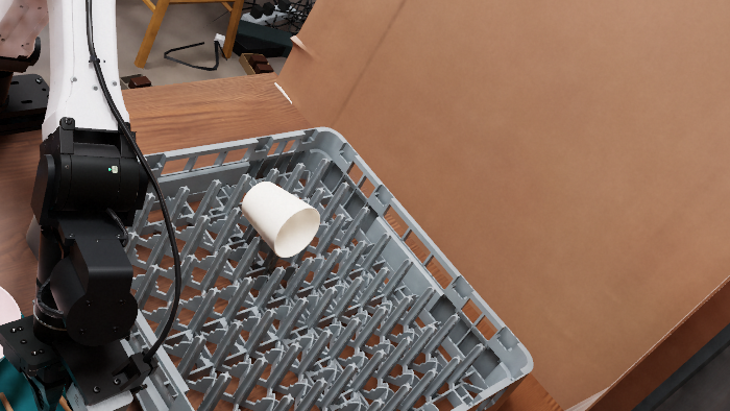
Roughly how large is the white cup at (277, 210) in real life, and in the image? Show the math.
Physical size ≈ 10.5 cm
Edge pixels: (255, 184), (307, 245)
Apparent size = √((307 − 255)² + (245 − 184)²) = 80 px
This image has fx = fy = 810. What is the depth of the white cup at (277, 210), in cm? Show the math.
Depth = focal length × physical size / apparent size = 810 × 10.5 / 80 = 106.3 cm
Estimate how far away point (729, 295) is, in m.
1.033
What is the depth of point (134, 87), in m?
2.485
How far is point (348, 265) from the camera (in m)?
1.161
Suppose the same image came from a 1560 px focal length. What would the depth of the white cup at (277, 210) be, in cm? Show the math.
Depth = focal length × physical size / apparent size = 1560 × 10.5 / 80 = 204.8 cm
